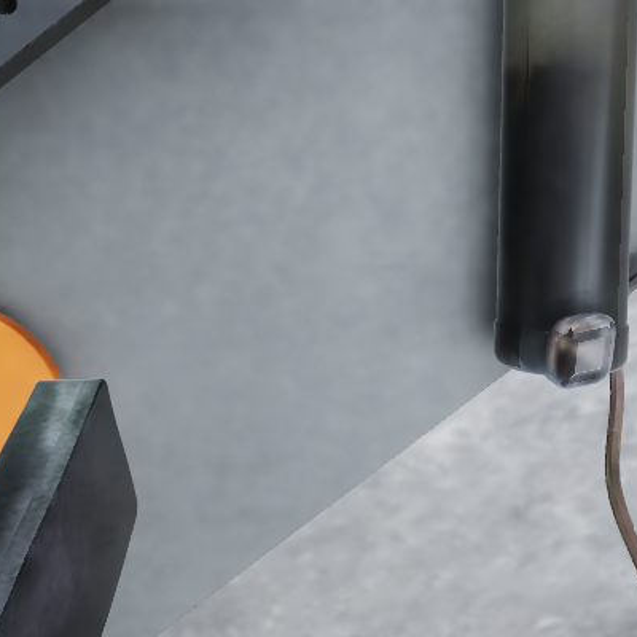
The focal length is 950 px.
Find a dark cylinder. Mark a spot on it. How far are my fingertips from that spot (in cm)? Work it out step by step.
Where the fingertips would meet: pixel (390, 415), depth ≈ 11.0 cm
Dark cylinder: pixel (561, 301), depth ≈ 27.1 cm
Forward = object depth - fingertip depth = 27.1 - 11.0 = 16.1 cm
Right of the fingertips ≈ 4.4 cm
Down from the fingertips ≈ -1.6 cm
Distance = √(forward² + right² + down²) = √(16.1² + 4.4² + (-1.6)²) = 16.8 cm
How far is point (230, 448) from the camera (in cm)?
31.1
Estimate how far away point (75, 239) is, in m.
0.297
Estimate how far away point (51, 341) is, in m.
0.301
